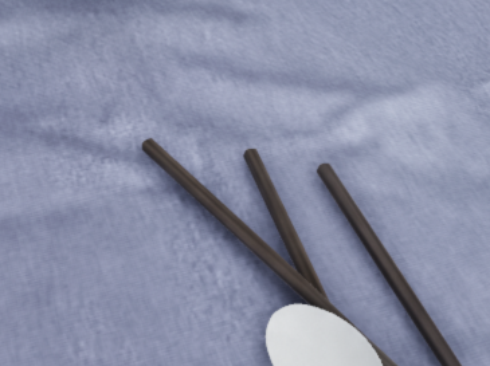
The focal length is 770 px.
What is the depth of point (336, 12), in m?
0.446
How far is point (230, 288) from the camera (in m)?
0.316
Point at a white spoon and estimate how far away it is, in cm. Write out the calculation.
Location: (325, 341)
Opposite edges: (270, 355), (378, 355)
Apparent size = 378 − 270 = 108 px
True size ≈ 4.0 cm
Distance = focal length × true size ÷ apparent size = 770 × 4.0 ÷ 108 = 28.5 cm
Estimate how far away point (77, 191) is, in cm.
34.3
